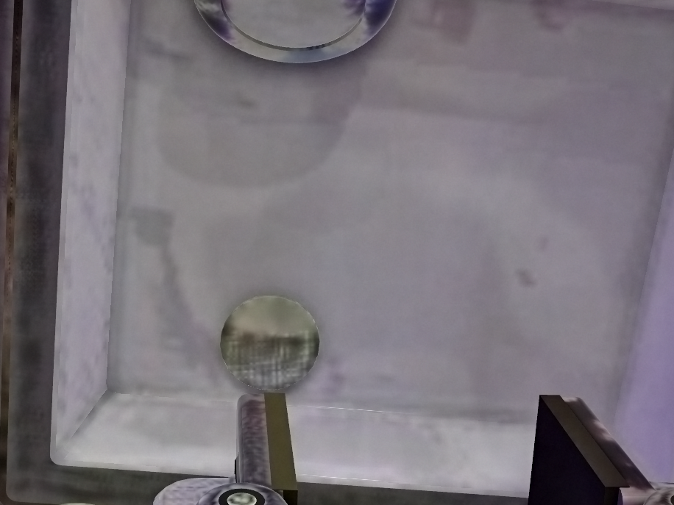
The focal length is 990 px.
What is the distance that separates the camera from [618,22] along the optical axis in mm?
202

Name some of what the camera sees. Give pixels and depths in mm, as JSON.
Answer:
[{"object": "small round disc", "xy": [285, 345], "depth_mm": 209}]

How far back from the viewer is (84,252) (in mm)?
188

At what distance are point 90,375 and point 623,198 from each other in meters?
0.117

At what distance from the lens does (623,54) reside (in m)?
0.204

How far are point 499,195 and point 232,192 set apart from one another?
55mm

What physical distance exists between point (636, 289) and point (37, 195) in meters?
0.126

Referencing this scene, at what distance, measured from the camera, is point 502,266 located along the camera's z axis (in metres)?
0.212

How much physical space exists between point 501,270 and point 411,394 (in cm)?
3.3

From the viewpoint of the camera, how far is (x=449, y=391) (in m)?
0.217

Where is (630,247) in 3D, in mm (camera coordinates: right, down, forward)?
(62, -1, 214)

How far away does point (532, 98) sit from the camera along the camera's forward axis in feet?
0.670

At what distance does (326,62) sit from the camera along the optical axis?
19.8 centimetres

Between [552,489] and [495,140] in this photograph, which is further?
[495,140]

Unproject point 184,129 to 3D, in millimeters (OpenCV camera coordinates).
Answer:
(-31, -25, 198)

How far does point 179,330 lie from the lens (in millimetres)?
208

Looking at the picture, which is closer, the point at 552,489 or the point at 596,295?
the point at 552,489

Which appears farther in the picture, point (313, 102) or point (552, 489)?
point (313, 102)
